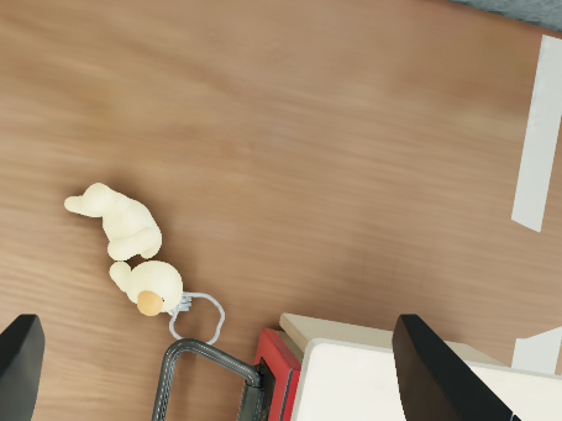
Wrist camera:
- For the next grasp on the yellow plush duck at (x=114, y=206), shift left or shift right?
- Left
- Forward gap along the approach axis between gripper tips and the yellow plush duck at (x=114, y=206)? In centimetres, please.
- ~17.9 cm
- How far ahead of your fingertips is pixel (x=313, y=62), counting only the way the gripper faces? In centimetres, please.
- ~25.9 cm
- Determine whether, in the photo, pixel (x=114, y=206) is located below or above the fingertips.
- Above
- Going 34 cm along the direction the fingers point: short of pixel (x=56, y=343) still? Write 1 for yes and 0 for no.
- 0
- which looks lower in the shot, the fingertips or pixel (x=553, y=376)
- Pixel (x=553, y=376)
